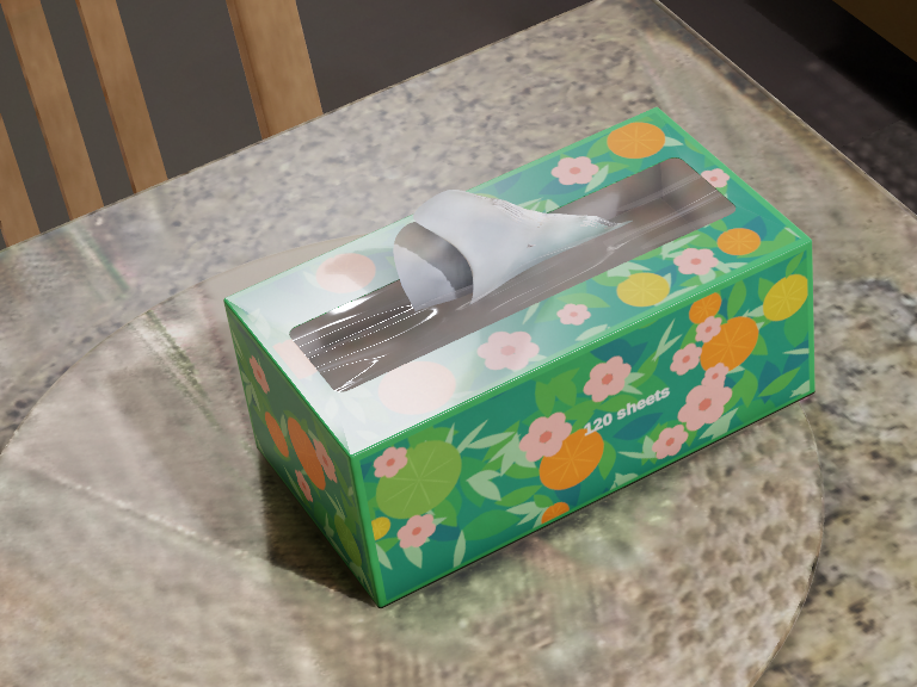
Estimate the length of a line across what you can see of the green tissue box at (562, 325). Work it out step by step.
Physical size ~ 24.9 cm
Endpoints: (272, 468), (786, 217)
Apparent size = sqrt((786 - 272)**2 + (468 - 217)**2) = 572 px
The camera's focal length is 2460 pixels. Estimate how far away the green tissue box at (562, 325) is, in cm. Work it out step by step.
Distance from the camera = focal length * physical size / apparent size = 2460 * 24.9 / 572 = 107.1 cm
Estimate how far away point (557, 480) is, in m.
1.054
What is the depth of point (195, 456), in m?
1.126
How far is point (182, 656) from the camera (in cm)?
103.6
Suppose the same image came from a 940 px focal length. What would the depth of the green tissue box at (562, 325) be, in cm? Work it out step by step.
Distance from the camera = focal length * physical size / apparent size = 940 * 24.9 / 572 = 40.9 cm
